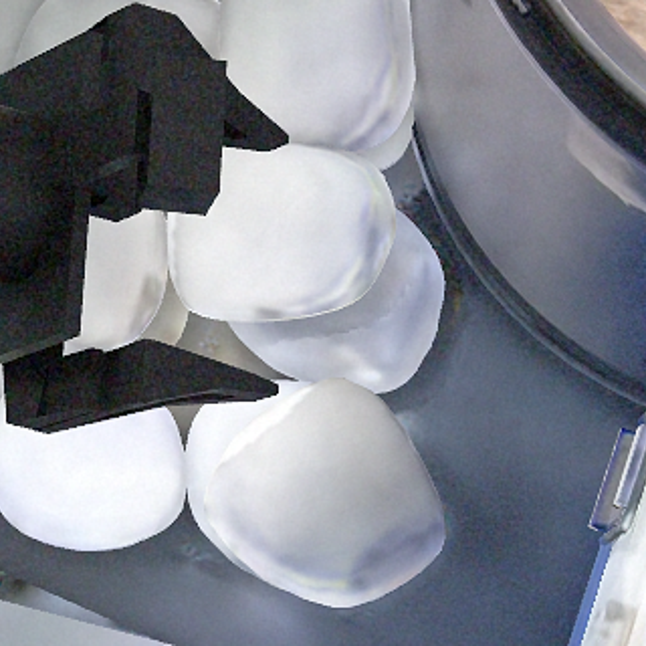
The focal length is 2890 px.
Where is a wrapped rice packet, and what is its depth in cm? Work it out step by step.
Pixel: (319, 505)
Opposite edges: (260, 413), (393, 590)
Apparent span = sqrt((393 - 260)**2 + (590 - 413)**2) = 221 px
True span ~ 9.6 cm
Distance = focal length * true span / apparent span = 2890 * 9.6 / 221 = 125.5 cm
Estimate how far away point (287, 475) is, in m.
1.232
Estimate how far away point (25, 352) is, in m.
0.934
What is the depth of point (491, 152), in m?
1.200
